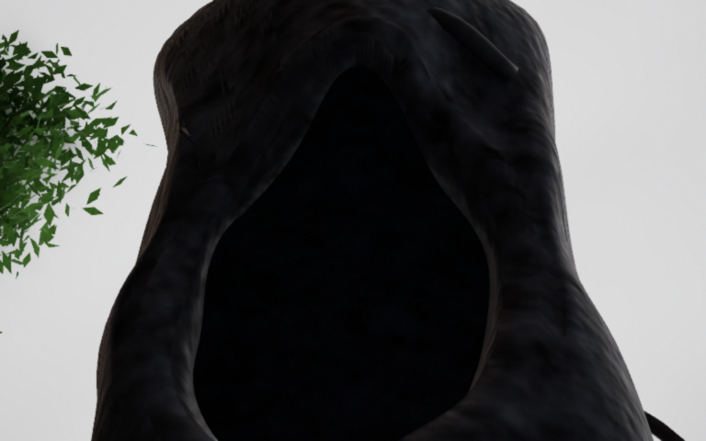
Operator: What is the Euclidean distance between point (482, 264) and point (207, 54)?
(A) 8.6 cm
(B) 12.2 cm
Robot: A
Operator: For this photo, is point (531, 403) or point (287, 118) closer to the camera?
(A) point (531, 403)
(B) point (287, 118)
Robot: A
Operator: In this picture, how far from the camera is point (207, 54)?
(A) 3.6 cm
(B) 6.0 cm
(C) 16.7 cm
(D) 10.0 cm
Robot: C
